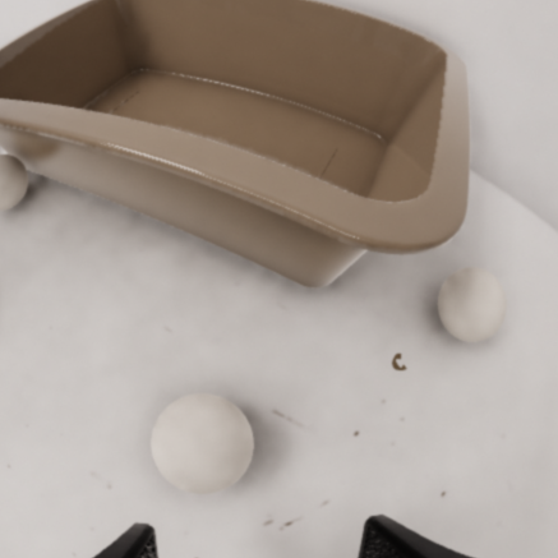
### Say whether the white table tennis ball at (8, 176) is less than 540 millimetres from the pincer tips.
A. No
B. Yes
B. Yes

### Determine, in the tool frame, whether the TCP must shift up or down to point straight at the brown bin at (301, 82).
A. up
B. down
A. up

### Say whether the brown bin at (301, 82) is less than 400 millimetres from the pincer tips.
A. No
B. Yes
B. Yes

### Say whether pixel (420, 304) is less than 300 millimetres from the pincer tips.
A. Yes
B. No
A. Yes

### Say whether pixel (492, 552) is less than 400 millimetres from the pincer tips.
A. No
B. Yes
B. Yes

